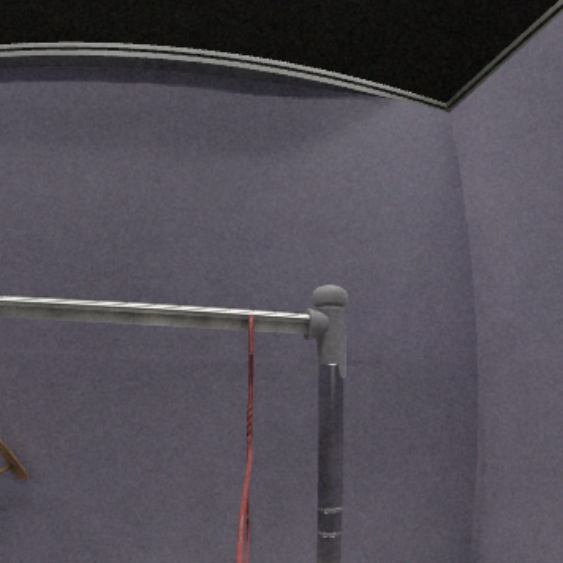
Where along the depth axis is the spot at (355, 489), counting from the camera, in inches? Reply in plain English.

Its depth is about 23.1 inches.

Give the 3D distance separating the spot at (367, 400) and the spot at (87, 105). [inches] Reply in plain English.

24.1 inches

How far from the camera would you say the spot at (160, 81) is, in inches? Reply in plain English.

Somewhere near 26.5 inches.

